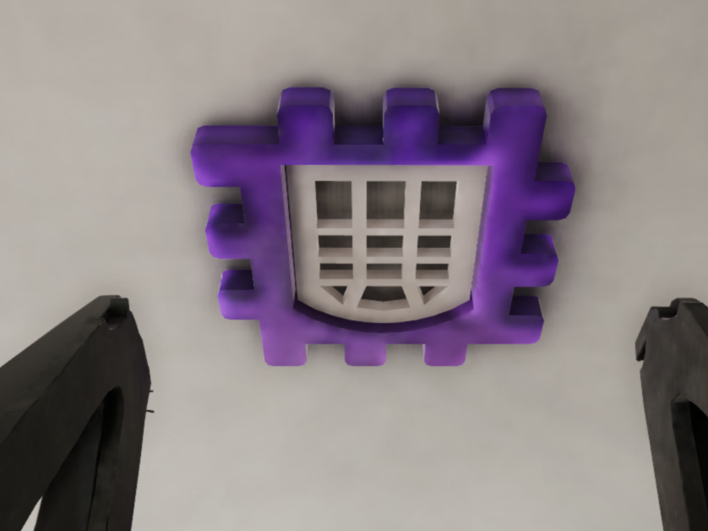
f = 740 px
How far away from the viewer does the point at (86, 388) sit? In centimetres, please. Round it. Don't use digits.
Eight centimetres.
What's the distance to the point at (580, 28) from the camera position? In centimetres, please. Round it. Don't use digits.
Nine centimetres.
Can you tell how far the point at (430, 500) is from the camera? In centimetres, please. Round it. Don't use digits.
Seventeen centimetres.
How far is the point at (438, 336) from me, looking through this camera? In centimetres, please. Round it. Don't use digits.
Thirteen centimetres.
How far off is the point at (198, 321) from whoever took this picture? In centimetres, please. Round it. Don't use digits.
Thirteen centimetres.
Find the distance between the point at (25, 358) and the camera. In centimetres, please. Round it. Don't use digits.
Eight centimetres.
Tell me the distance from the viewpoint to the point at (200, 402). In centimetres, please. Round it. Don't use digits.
Fifteen centimetres.
